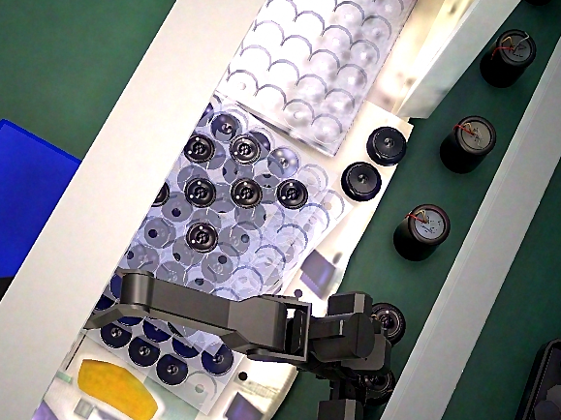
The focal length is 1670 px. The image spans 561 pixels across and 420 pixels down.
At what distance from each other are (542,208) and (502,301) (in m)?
0.16

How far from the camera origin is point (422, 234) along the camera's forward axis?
2376mm

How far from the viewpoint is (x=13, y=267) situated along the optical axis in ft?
8.51

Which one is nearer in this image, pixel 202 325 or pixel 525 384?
pixel 202 325

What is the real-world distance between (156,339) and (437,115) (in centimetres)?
56.9

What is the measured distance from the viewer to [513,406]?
240.8cm

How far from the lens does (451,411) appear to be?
2.39 meters

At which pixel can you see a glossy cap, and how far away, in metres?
[203,151], 2.359 metres

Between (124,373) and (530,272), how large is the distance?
628 millimetres

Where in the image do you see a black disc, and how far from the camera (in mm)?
(362, 188), 2424 mm

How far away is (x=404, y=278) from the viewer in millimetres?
2437

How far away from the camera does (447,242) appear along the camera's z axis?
2.47 meters

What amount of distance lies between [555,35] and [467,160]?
30.2 cm

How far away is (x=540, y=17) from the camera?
8.593 ft

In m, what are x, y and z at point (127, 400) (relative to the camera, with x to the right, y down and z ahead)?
(-0.208, 0.258, 2.273)

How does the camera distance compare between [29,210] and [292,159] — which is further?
[29,210]

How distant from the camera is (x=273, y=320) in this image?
6.749 feet

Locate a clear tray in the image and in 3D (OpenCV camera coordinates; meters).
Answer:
(153,253), at (-0.174, 0.059, 2.298)

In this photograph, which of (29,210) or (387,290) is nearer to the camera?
(387,290)

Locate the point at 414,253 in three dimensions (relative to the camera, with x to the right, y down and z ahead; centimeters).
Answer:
(19.2, 6.2, 241.1)
